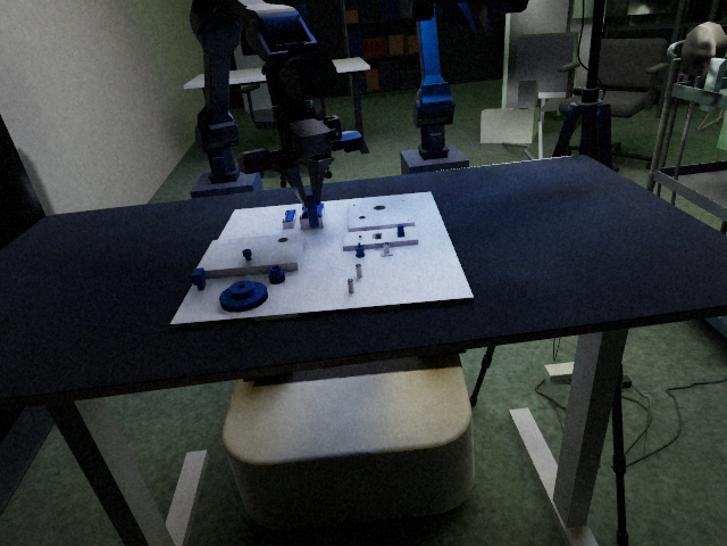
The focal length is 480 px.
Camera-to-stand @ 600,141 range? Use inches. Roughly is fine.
Measured from the camera, the stand @ 600,141 is 41 inches away.
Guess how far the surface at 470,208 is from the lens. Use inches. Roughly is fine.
Measured from the camera, the surface at 470,208 is 34 inches away.
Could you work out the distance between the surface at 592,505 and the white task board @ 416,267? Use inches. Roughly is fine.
Measured in 3D, the distance from the surface at 592,505 to the white task board @ 416,267 is 39 inches.
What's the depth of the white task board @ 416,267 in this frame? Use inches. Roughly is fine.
The white task board @ 416,267 has a depth from the camera of 27 inches.
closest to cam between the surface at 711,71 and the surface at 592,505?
Of the two, the surface at 711,71 and the surface at 592,505, the one nearest the camera is the surface at 592,505.
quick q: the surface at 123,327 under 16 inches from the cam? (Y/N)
N
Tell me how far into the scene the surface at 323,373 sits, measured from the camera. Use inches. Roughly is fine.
The range from the camera to the surface at 323,373 is 54 inches.
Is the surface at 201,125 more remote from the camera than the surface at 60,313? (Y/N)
Y
